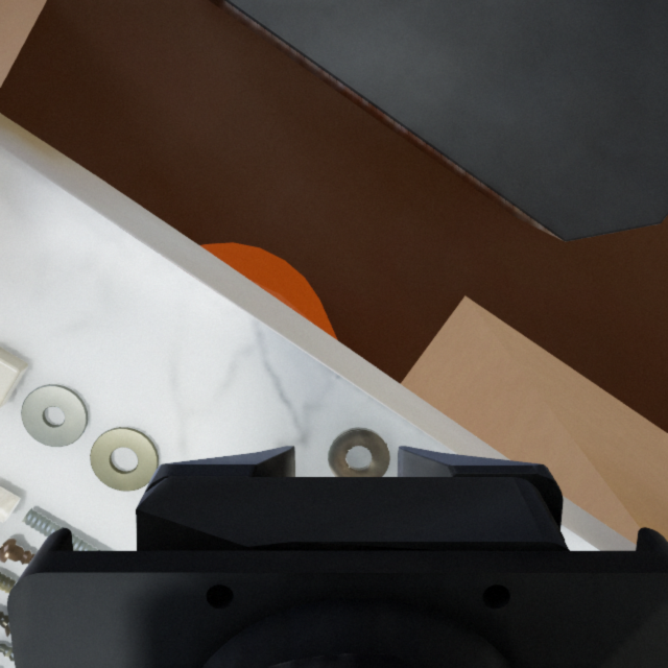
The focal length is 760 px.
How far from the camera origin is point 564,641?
4.42 inches

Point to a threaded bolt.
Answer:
(50, 527)

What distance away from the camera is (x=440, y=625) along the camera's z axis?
108mm

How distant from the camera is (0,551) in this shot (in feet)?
0.742

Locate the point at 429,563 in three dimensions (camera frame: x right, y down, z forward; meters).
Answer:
(0.014, 0.034, 0.112)

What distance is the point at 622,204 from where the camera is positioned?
687mm

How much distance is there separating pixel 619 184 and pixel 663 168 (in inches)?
1.58

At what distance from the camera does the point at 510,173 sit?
68.1 centimetres

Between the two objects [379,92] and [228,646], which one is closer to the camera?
[228,646]

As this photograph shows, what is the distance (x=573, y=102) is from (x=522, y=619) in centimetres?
63.1

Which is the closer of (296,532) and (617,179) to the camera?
(296,532)

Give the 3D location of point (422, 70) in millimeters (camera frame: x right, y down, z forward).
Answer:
(76, -228, 658)

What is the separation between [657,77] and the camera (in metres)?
0.659

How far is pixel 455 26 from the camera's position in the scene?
0.649m

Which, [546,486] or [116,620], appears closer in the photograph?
[116,620]

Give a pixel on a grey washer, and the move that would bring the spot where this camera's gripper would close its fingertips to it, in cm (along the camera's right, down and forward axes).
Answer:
[49,395], offset (-8.5, -2.1, 0.2)

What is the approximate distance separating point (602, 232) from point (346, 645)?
65.5 cm

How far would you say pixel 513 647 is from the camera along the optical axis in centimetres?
11.3

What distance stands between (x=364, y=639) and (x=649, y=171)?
2.190 feet
